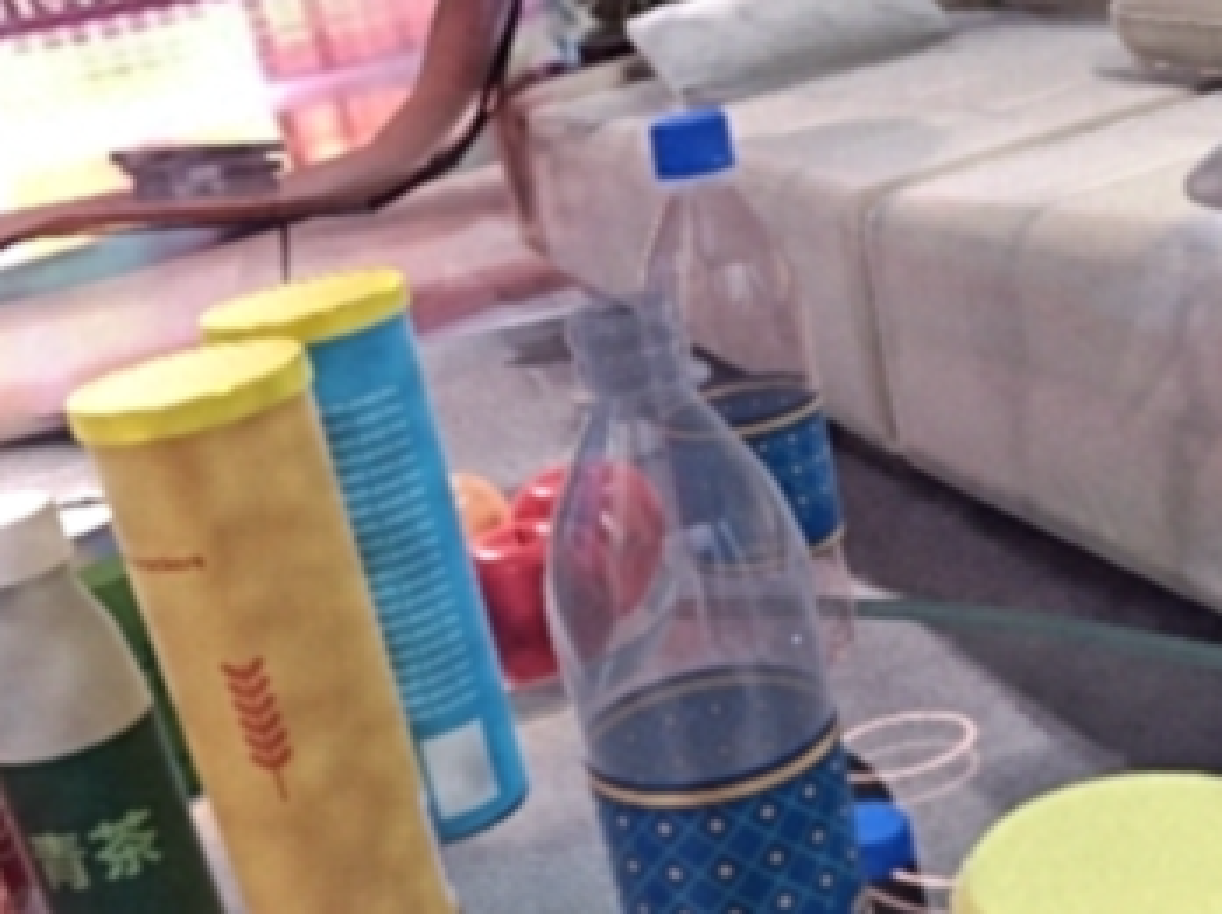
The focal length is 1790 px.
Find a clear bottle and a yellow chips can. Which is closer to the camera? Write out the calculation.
Clear bottle: pixel (705, 597), depth ≈ 39.6 cm
Yellow chips can: pixel (271, 712), depth ≈ 53.9 cm
Comparison: 39.6 < 53.9
Closer to the camera: clear bottle
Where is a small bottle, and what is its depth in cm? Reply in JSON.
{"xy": [22, 632], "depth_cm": 55.0}
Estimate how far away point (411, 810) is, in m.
0.579
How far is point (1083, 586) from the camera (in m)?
1.711
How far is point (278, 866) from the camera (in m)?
0.563
